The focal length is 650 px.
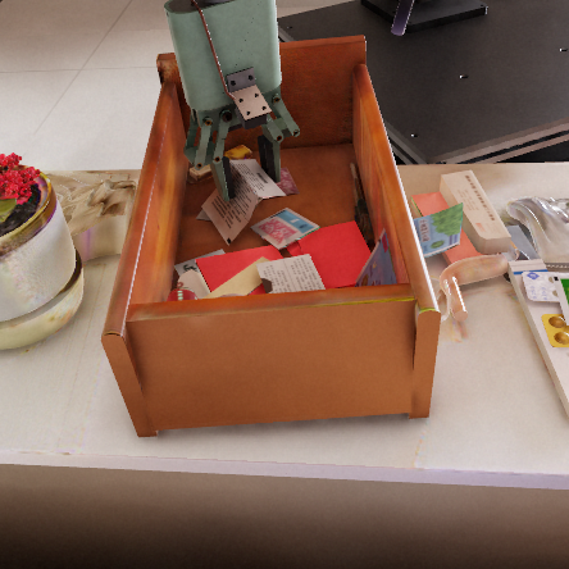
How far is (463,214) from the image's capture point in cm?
68.8

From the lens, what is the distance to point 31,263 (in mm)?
575

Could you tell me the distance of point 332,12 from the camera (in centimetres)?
125.9

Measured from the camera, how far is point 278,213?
71.7 centimetres

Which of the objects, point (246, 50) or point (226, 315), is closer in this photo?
point (226, 315)

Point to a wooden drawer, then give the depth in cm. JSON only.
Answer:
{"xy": [346, 345], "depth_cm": 48.2}

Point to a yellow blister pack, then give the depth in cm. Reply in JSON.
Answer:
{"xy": [561, 336], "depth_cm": 55.8}

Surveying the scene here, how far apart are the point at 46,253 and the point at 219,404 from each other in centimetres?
21.9

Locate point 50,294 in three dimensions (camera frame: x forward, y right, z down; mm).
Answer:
(609, -220, 9)

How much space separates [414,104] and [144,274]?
587 millimetres

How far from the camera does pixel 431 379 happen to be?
1.645 ft

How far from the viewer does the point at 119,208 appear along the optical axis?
0.69 meters

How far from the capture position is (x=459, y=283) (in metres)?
0.63

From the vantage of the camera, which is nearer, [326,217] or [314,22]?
[326,217]

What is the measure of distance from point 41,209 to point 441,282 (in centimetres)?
37.6

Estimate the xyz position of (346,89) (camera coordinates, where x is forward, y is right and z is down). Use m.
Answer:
(0.769, 0.074, -0.232)

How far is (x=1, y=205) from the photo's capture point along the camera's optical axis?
570mm

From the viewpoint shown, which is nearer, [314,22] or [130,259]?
[130,259]

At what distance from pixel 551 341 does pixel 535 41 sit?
725 mm
